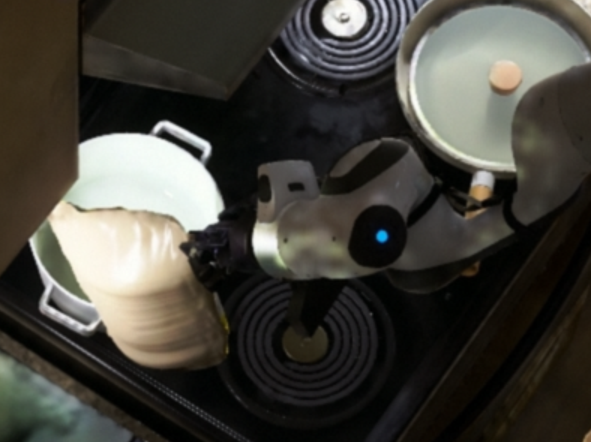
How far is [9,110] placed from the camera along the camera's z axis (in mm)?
3643

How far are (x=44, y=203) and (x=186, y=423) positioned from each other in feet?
1.95

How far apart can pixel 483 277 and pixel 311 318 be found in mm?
617

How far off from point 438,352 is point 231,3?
0.85m

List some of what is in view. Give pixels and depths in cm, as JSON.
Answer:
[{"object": "bag", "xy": [155, 306], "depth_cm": 419.8}]

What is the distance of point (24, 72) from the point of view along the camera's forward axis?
3.62 meters

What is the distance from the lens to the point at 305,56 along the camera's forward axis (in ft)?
15.31

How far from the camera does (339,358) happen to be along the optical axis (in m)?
4.48

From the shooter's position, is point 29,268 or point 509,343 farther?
point 509,343

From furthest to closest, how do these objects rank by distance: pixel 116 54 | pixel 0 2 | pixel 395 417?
pixel 395 417 → pixel 116 54 → pixel 0 2

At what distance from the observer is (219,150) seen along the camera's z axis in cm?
461.5

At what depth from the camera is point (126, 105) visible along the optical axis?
15.207 ft

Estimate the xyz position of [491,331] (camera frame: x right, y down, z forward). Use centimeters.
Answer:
(25.5, 14.5, 465.9)

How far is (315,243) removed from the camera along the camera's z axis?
3.84 metres

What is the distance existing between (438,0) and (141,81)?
95.1 centimetres

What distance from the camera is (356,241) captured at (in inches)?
150.00

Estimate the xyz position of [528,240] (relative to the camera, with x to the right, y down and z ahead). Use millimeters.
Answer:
(298, 25, 4573)

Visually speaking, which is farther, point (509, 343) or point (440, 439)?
point (509, 343)
